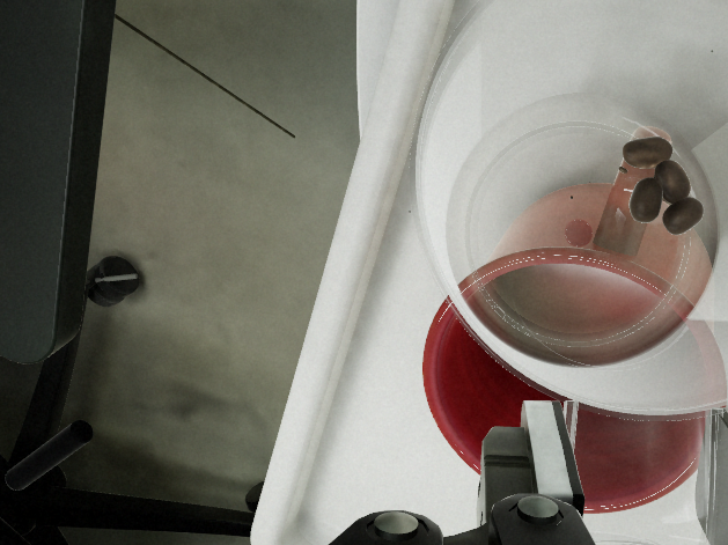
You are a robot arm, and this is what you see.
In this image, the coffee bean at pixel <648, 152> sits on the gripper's right.
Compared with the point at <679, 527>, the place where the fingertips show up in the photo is higher.
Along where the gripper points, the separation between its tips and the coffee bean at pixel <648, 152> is 3.3 inches.
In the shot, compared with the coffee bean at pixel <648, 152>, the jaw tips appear lower.
